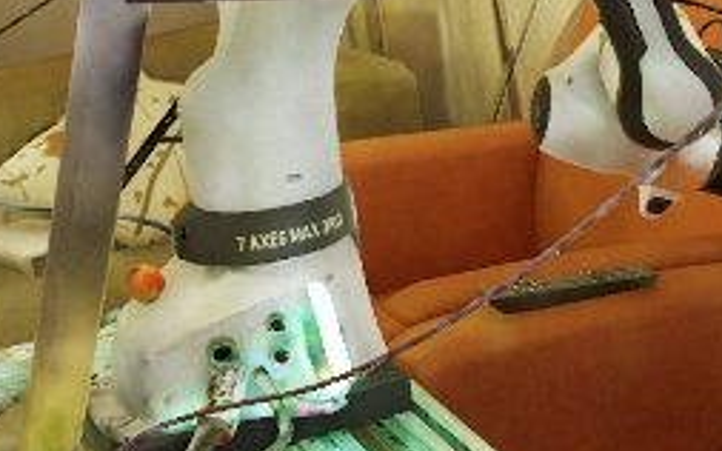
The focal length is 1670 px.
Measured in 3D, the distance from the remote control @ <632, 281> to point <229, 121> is 0.61 meters.
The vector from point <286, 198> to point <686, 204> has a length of 0.96 meters.
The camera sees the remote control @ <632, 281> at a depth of 1.63 meters.
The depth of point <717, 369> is 1.66 meters.
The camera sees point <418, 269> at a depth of 2.34 meters.
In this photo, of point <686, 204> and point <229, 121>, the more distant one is point <686, 204>.
